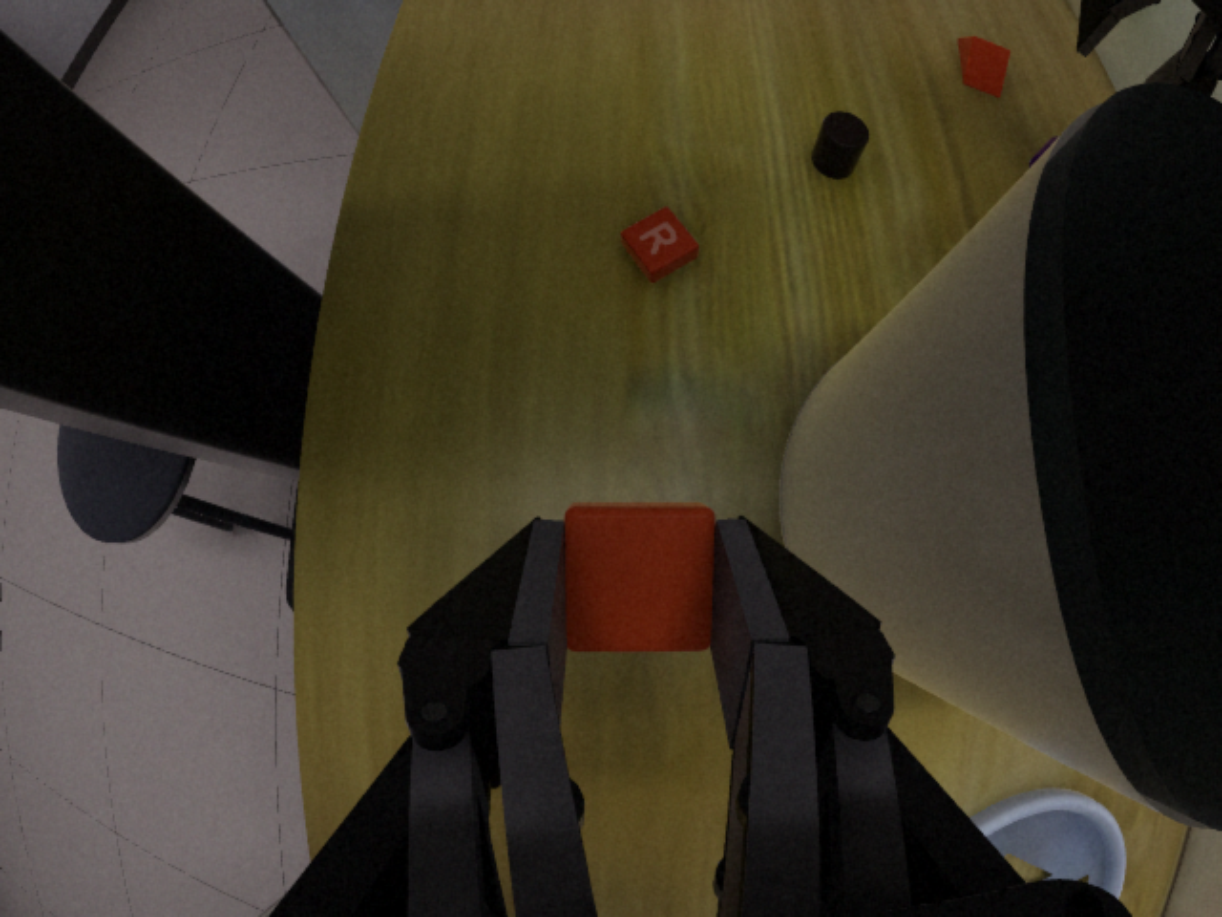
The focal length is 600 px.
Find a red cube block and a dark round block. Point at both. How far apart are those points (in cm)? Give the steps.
Red cube block: pixel (615, 570), depth ≈ 12.0 cm
Dark round block: pixel (841, 157), depth ≈ 29.0 cm
Difference across the image ≈ 23.0 cm
Depth difference = 29.0 - 12.0 = 17.0 cm
Distance = √(difference across the image² + depth difference²) = √(23.0² + 17.0²) = 28.6 cm
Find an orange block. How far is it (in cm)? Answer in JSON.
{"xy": [990, 77], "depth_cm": 30.9}
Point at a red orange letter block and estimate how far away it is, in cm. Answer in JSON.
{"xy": [650, 239], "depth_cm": 30.0}
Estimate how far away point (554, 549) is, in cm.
10.9
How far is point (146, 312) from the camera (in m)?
0.259
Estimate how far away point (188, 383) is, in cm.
30.4
